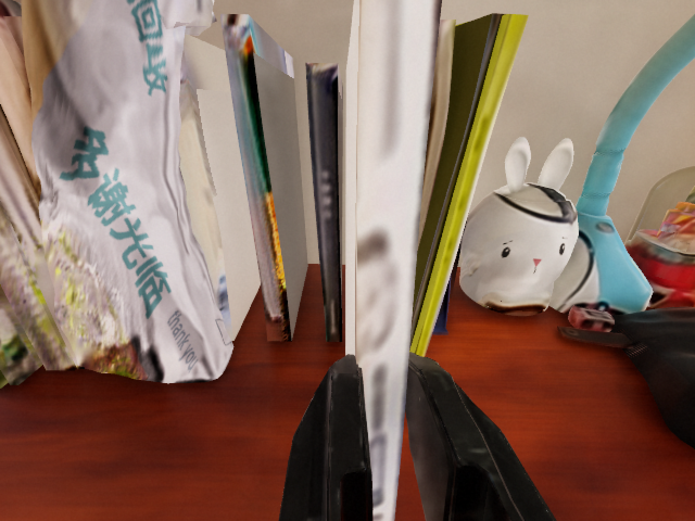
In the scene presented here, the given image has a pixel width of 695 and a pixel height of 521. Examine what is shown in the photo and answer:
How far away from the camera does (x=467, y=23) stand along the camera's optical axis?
0.186 meters

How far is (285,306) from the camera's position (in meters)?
0.288

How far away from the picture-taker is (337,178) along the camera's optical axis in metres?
0.234

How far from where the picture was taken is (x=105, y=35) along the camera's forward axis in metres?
0.147

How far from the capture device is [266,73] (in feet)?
0.742

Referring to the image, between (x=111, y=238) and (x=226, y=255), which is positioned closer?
(x=111, y=238)

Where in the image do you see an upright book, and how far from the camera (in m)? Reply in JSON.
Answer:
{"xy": [457, 216], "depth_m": 0.213}

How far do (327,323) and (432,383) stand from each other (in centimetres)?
23.3

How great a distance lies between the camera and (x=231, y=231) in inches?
11.21

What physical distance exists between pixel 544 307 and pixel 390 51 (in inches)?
14.81

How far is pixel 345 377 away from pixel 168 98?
189 millimetres

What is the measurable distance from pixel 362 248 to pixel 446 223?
16.5cm

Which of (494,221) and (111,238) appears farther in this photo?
(494,221)

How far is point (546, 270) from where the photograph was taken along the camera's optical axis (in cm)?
32.6

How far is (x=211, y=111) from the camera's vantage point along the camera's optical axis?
242 mm

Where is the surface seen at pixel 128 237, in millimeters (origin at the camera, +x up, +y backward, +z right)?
(14, -186, -131)

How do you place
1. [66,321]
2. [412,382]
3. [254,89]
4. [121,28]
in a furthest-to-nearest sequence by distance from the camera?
1. [66,321]
2. [254,89]
3. [121,28]
4. [412,382]

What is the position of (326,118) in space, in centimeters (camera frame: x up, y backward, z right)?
(9.8, -21.5, -1.5)
